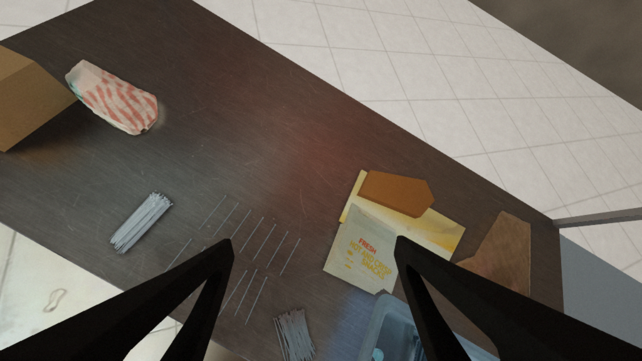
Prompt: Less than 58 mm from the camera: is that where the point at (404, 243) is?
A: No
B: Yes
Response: A

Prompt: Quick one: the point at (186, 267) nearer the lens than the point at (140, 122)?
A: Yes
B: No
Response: A

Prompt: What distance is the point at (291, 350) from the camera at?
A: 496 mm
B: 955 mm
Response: A

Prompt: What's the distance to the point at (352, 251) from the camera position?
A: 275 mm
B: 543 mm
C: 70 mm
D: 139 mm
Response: B

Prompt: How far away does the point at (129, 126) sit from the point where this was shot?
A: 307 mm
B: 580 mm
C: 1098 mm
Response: B

